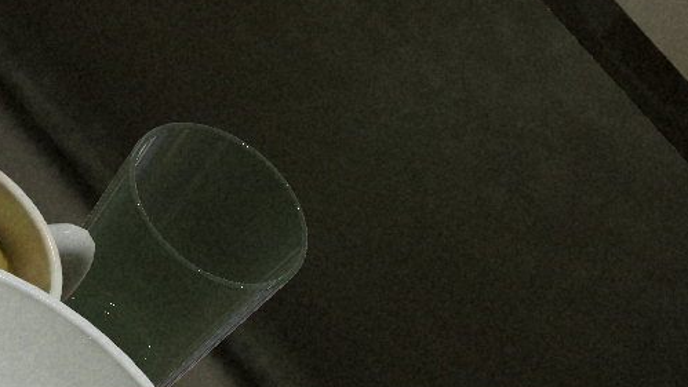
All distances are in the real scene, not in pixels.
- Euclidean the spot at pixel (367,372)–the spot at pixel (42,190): 145 mm
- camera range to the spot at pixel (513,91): 565 mm
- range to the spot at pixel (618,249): 563 mm
